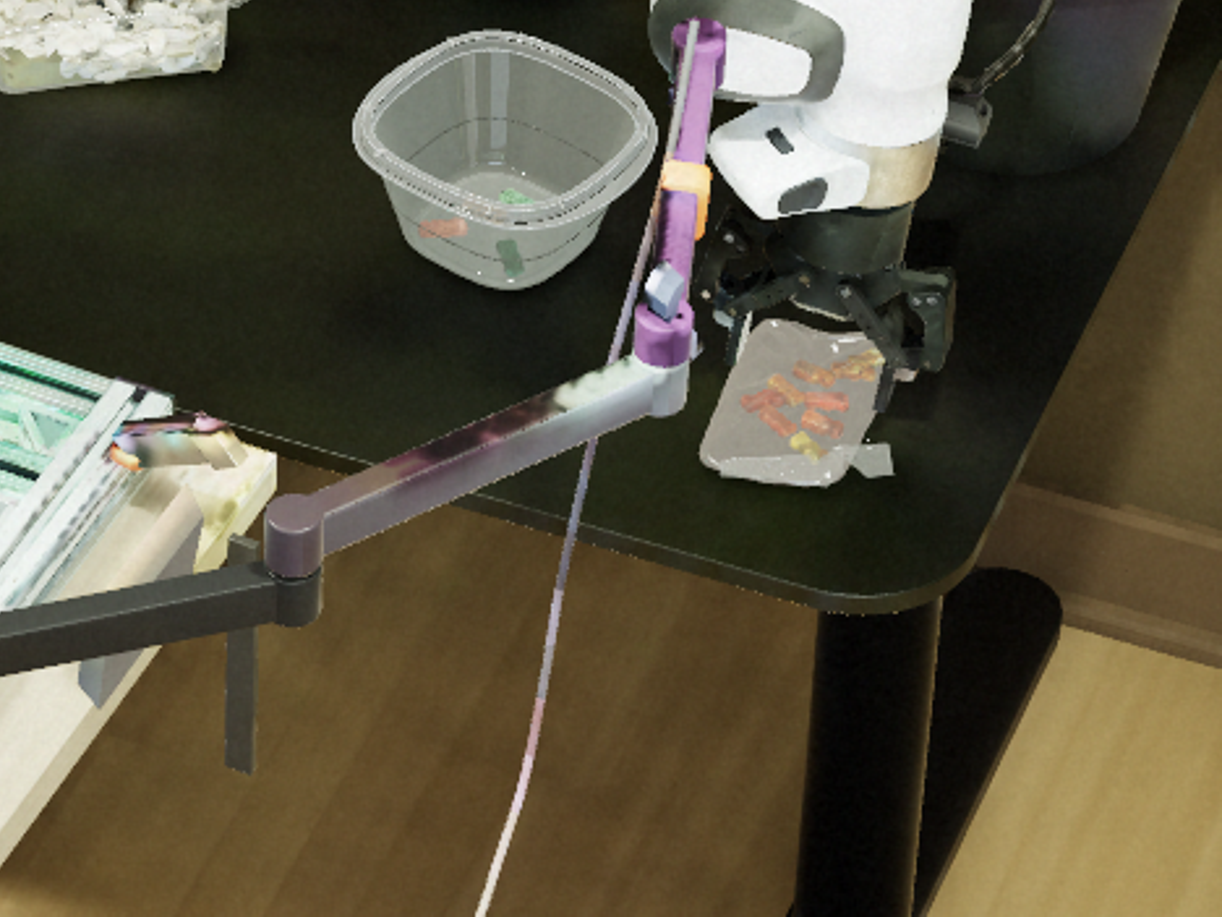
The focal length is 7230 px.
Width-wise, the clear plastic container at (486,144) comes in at 0.16 meters.
